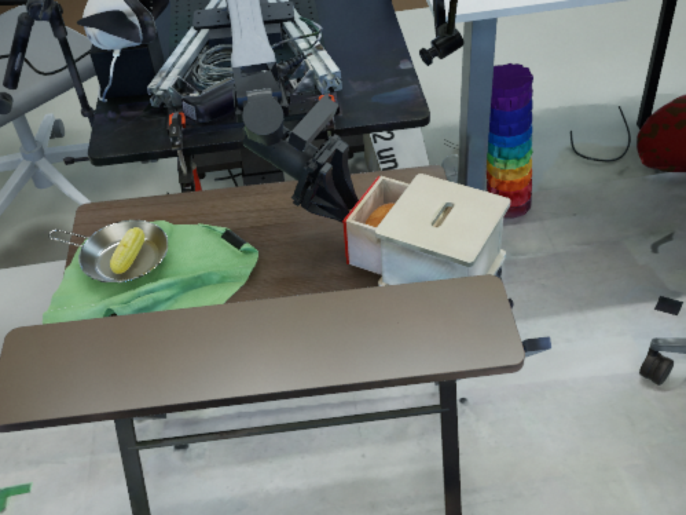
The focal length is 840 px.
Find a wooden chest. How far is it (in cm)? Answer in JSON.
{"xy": [426, 241], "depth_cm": 115.3}
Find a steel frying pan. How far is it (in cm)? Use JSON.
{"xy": [91, 251], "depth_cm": 131.4}
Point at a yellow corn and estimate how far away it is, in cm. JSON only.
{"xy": [124, 260], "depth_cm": 127.4}
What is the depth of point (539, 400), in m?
1.94
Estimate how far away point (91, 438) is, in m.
1.93
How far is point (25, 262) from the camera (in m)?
2.36
